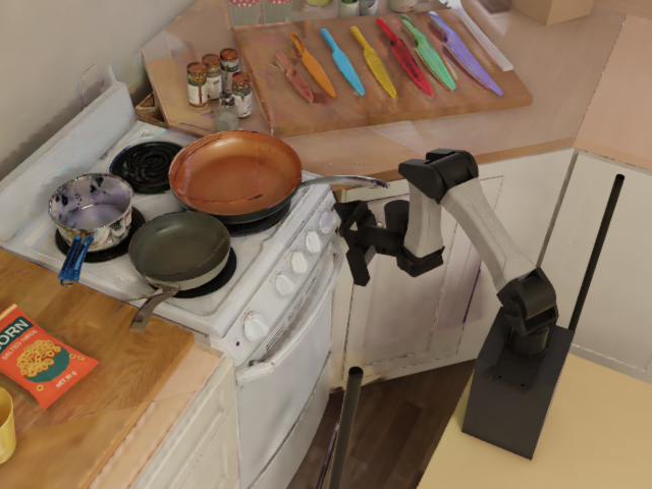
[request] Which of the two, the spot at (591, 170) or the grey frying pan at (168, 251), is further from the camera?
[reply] The spot at (591, 170)
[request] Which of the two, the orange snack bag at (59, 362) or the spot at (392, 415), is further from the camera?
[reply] The spot at (392, 415)
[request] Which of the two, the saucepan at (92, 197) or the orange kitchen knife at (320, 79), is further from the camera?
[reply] The orange kitchen knife
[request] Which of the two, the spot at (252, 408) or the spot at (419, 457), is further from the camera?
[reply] The spot at (419, 457)
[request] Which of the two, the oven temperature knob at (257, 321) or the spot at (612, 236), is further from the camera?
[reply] The spot at (612, 236)
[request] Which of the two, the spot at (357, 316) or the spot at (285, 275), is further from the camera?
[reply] The spot at (357, 316)
